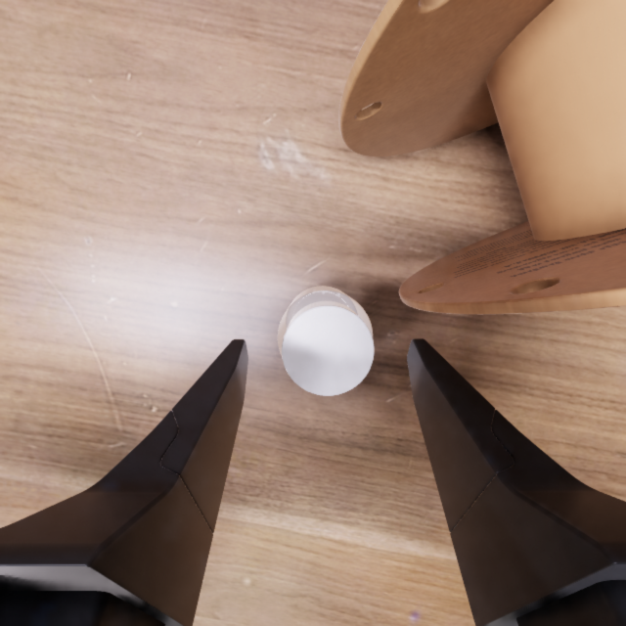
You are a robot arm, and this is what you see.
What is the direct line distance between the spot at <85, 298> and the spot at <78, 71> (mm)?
about 130 millimetres
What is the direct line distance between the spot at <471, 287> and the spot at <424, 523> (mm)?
about 205 millimetres
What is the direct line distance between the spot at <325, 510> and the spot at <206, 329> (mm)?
about 144 millimetres
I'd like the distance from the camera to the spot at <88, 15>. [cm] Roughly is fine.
about 19 centimetres
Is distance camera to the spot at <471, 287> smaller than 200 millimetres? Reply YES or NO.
YES
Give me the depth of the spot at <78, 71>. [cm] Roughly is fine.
about 19 centimetres
